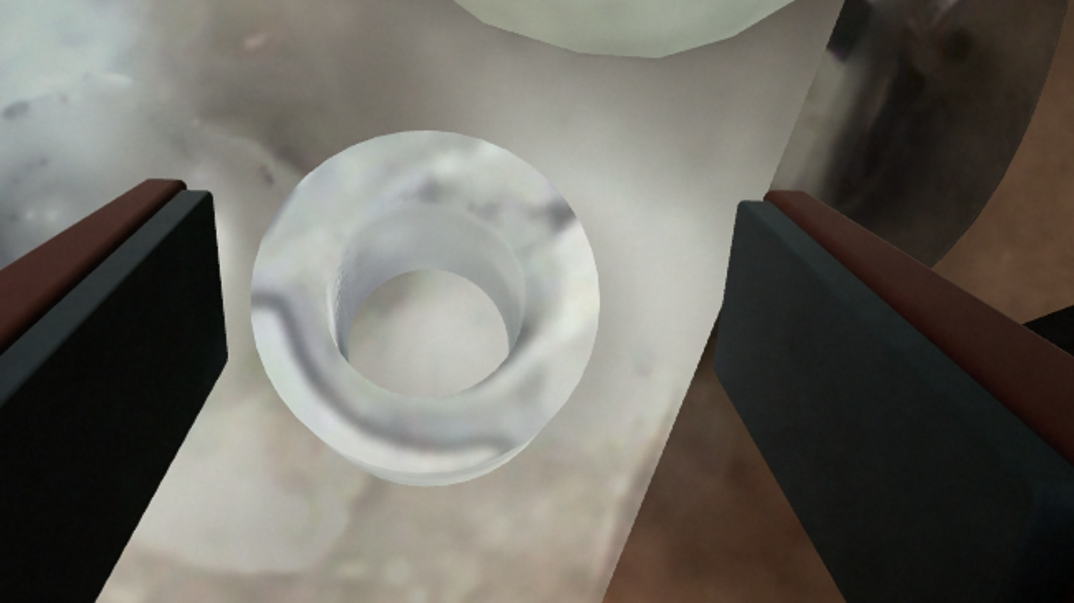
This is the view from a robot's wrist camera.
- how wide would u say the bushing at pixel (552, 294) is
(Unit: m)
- About 0.038 metres
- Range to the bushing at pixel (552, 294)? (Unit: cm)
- About 10.5 centimetres
